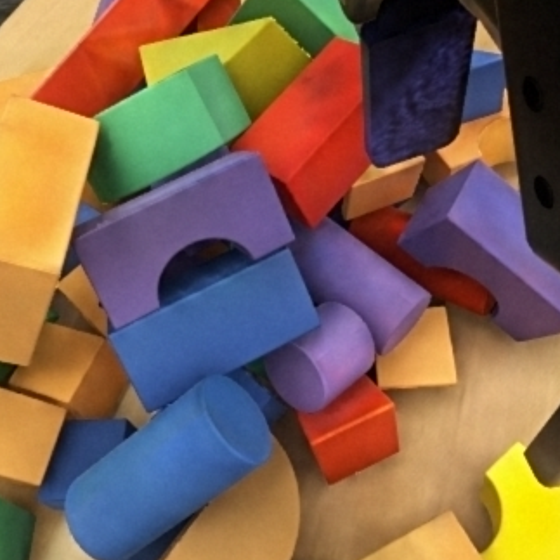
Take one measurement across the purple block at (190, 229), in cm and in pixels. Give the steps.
Real size ~ 7.5 cm
Endpoints: (90, 280), (273, 189)
Size in the image = sqrt((273 - 90)**2 + (280 - 189)**2) = 204 px
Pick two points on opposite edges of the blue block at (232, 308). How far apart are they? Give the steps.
Real size ~ 7.4 cm
Endpoints: (121, 364), (299, 275)
Size in the image = sqrt((299 - 121)**2 + (364 - 275)**2) = 199 px
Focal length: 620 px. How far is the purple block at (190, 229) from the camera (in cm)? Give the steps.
Distance from the camera = focal length * real size / size in the image = 620 * 7.5 / 204 = 22.8 cm
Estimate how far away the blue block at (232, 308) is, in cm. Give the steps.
Distance from the camera = focal length * real size / size in the image = 620 * 7.4 / 199 = 23.1 cm
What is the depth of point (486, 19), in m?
0.07
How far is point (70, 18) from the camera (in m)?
0.57
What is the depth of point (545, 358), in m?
0.29
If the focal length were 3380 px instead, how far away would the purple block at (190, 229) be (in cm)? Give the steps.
Distance from the camera = focal length * real size / size in the image = 3380 * 7.5 / 204 = 124.3 cm
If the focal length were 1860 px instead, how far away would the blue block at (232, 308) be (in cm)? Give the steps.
Distance from the camera = focal length * real size / size in the image = 1860 * 7.4 / 199 = 69.2 cm
